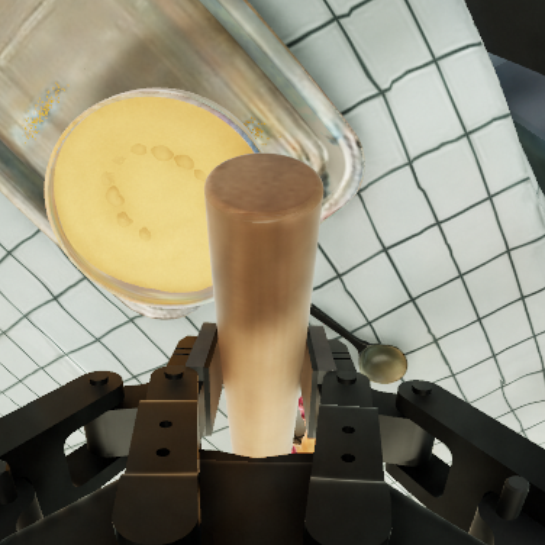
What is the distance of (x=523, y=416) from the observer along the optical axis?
398mm

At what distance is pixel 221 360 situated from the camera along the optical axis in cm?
14.6

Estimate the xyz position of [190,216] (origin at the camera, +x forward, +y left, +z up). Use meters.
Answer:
(0.240, 0.043, 0.029)

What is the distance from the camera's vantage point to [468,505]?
0.09 meters

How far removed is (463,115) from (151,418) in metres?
0.23

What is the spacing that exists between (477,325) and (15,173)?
0.34m

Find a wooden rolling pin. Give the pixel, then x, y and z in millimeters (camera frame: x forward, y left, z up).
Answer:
(258, 300), at (111, 3, -7)

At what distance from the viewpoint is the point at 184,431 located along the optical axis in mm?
82

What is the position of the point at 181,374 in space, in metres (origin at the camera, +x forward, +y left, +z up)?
(0.112, 0.022, -0.025)

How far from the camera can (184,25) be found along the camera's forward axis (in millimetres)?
215

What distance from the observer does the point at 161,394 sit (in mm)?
104

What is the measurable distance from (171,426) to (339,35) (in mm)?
211

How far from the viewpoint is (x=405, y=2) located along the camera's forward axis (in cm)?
20.7

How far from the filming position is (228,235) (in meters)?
0.10

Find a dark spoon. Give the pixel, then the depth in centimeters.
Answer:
(393, 361), 34.2 centimeters

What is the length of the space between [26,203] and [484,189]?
282 millimetres

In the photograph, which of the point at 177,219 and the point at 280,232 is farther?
the point at 177,219

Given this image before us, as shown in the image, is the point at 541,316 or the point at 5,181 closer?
the point at 5,181
